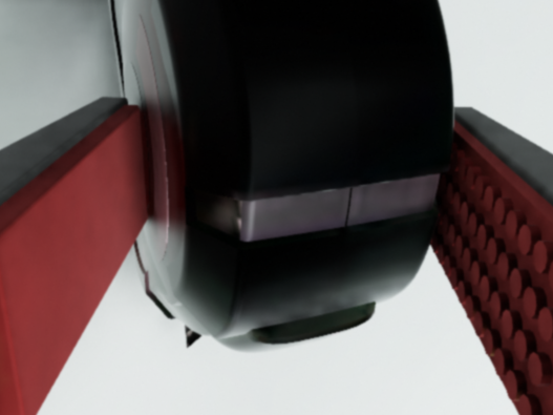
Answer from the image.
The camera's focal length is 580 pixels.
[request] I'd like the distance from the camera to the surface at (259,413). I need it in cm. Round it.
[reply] 19
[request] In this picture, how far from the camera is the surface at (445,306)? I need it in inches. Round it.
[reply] 8
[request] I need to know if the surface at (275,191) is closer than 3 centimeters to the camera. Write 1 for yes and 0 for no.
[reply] 0
